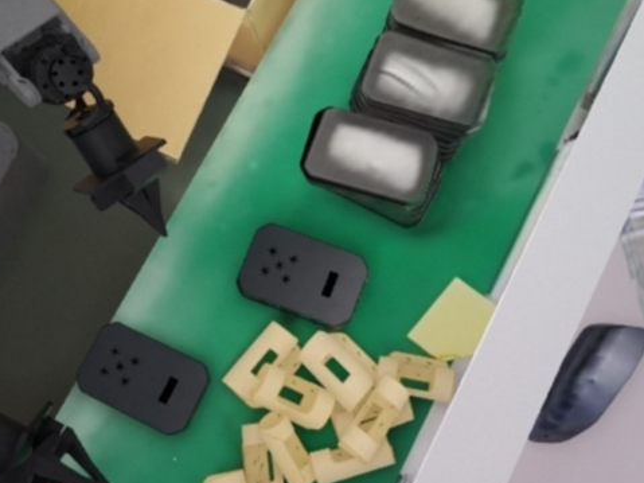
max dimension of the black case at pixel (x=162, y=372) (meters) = 0.15
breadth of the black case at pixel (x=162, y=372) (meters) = 0.09
